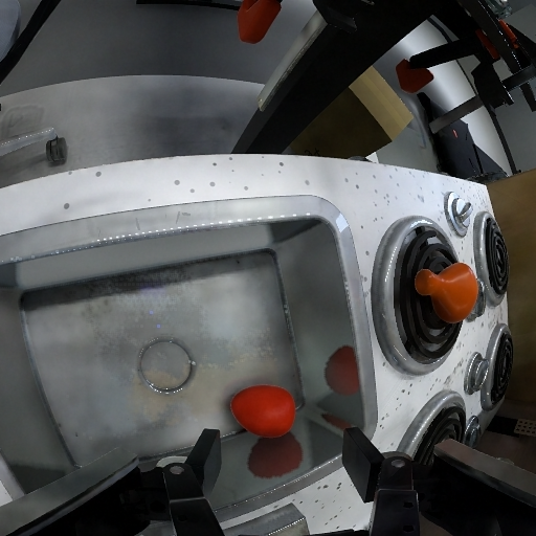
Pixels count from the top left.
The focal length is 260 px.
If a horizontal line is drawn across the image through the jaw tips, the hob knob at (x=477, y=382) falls above it.
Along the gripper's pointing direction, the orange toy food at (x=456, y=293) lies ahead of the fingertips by 2.9cm.
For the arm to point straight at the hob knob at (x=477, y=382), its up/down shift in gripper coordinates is 3.1cm down.
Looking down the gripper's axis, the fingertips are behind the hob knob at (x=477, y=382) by 11.0cm.
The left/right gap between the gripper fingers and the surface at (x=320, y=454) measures 2.9cm to the right.
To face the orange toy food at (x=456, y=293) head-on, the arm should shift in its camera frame up.
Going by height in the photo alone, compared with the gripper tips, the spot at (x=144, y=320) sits higher.
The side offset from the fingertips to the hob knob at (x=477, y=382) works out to 23.4cm to the right.
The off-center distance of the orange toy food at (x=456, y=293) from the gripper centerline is 12.5cm to the right.
